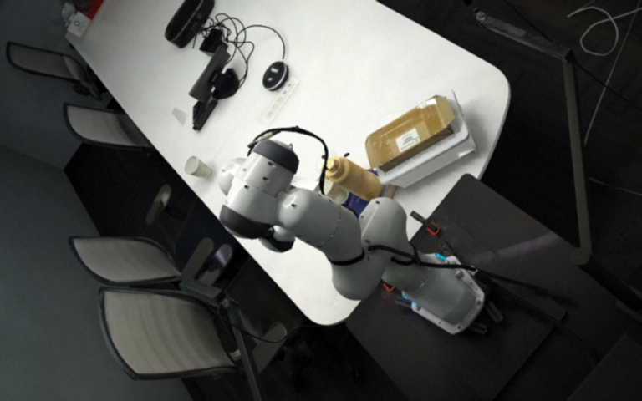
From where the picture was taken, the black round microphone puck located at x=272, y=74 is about 9.1 feet away.
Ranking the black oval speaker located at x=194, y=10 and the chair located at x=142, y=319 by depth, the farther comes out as the black oval speaker.
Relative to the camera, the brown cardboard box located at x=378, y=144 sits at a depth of 6.8 feet.
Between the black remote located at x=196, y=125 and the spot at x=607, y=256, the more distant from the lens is the black remote located at x=196, y=125.
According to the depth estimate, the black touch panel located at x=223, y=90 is 9.7 feet from the camera.
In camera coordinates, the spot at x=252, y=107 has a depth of 9.3 feet.
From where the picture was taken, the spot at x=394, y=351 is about 5.9 feet away.
